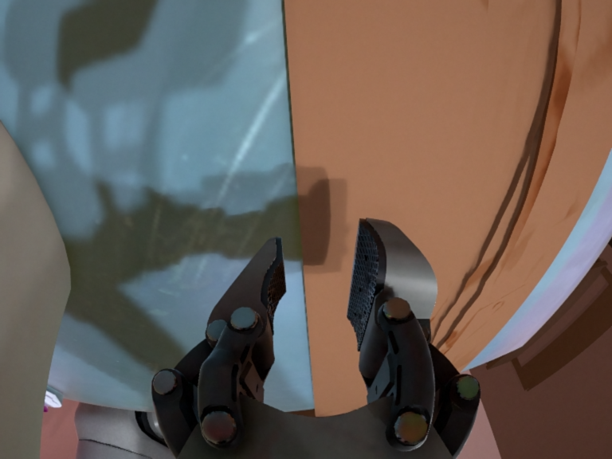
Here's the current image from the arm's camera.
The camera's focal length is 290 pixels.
Q: Is the camera more than 40 mm away from the spot at (x=398, y=80)?
A. Yes
B. No
A: A
Q: How far does the camera sit from the spot at (x=595, y=133)?
A. 117 mm
B. 74 mm
A: A
Q: Estimate the camera's range to the spot at (x=400, y=274).
A. 23 mm
B. 43 mm
C. 81 mm
D. 151 mm
A: C
Q: As seen in the photo, which lies farther from the camera: the spot at (x=448, y=372) or the spot at (x=319, y=111)?
A. the spot at (x=448, y=372)
B. the spot at (x=319, y=111)
A: B
Q: Tell me the distance between the spot at (x=319, y=111) and the spot at (x=595, y=133).
A. 193 mm
B. 331 mm
A: A
Q: i need the depth for the spot at (x=26, y=190)
A. 94 mm
B. 188 mm
A: A
Q: How far do you reckon the spot at (x=530, y=21) is from the spot at (x=398, y=80)?
A. 16 mm
B. 76 mm
C. 166 mm
D. 34 mm
A: B
Q: what is distance of the spot at (x=530, y=21) to the camera
A. 278 mm
B. 146 mm
C. 76 mm
D. 40 mm
A: C
